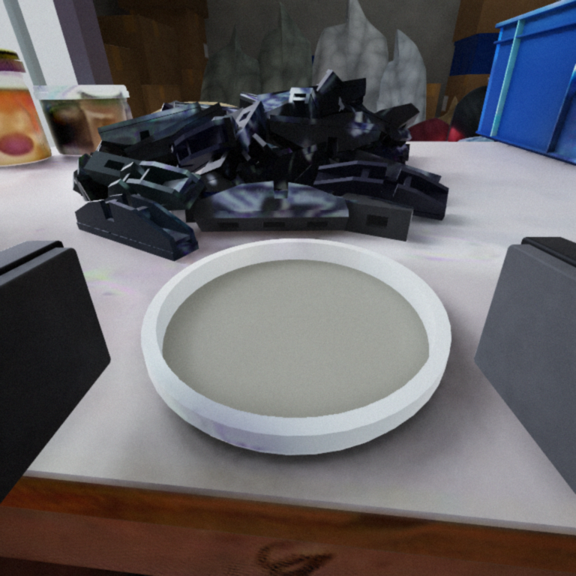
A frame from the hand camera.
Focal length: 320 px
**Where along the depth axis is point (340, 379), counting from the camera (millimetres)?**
Around 80 mm

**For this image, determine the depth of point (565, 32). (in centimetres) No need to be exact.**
Around 30 cm

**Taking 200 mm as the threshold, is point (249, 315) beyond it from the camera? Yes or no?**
No

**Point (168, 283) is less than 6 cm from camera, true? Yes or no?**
No

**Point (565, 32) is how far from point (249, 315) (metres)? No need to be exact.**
Around 0.42 m

